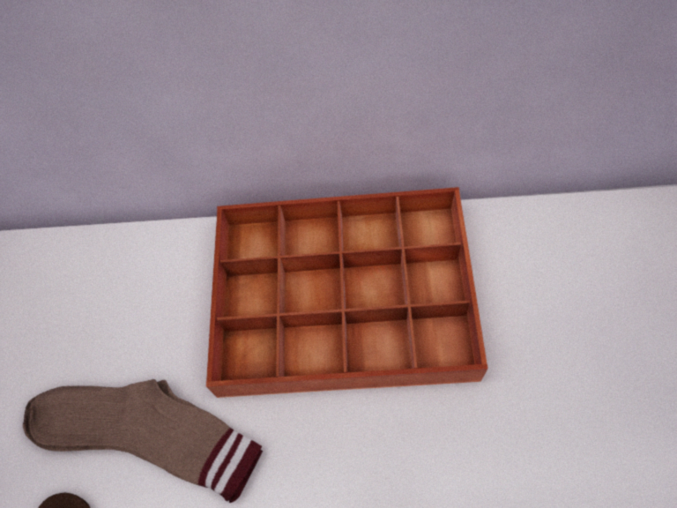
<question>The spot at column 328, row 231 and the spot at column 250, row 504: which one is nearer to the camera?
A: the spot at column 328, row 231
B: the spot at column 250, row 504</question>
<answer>B</answer>
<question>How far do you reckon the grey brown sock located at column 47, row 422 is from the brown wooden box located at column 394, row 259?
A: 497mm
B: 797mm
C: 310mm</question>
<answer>A</answer>
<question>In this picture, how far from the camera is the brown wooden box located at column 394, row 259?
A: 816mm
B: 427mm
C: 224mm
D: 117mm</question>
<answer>A</answer>
